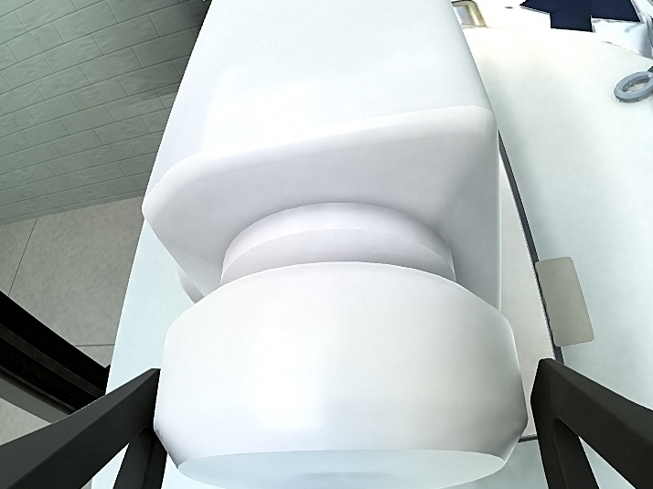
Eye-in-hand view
- What is the full left/right, up/down, forward/back move of the jaws toward the white sewing machine at x=328, y=102?
- 5 mm to the left, 64 mm up and 11 mm forward
- What would it take, sideways and vertically, for the arm to point at the surface at x=419, y=185?
- 14 mm to the right and 47 mm up
- How far away along the pointing direction is the surface at x=419, y=185 from the gripper fingertips?
- 10 mm
- What forward advance puts the fingertips level with the surface at x=212, y=232?
- 17 mm
